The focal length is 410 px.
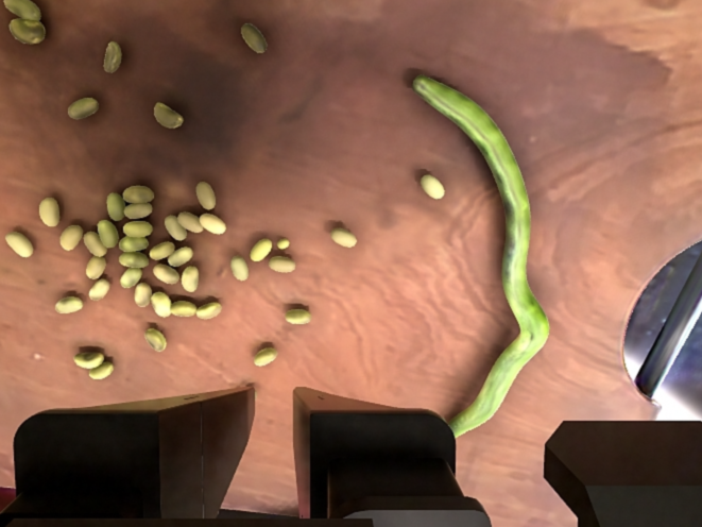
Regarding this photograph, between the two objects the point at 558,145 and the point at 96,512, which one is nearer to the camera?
the point at 96,512

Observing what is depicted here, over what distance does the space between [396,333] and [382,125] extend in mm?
94

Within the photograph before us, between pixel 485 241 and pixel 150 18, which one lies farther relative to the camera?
pixel 485 241

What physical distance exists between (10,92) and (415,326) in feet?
0.632

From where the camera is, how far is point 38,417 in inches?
3.04

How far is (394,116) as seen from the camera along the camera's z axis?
0.157 m

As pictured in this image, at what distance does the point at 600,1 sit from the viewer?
0.147 m

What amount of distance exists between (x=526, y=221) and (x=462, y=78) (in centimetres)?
6.1

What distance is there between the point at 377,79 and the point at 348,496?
0.136m

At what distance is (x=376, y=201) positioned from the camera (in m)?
0.170

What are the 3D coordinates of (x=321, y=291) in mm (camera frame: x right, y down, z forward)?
(-14, 12, 184)

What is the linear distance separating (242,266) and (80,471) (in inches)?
3.96

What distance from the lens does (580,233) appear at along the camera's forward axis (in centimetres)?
18.1

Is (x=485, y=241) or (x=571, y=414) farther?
(x=571, y=414)

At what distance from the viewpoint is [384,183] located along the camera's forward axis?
0.167 metres

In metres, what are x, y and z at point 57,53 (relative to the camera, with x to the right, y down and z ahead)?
(-0.109, -0.078, 0.139)

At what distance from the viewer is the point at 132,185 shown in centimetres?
16.0

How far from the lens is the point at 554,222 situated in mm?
179

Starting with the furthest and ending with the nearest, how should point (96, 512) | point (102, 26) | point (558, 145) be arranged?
1. point (558, 145)
2. point (102, 26)
3. point (96, 512)

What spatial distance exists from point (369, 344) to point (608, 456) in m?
0.131

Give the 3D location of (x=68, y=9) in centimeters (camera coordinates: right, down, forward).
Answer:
(-10.2, -9.2, 13.4)

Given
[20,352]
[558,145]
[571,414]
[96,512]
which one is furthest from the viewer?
[571,414]

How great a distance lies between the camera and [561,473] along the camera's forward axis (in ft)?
0.222
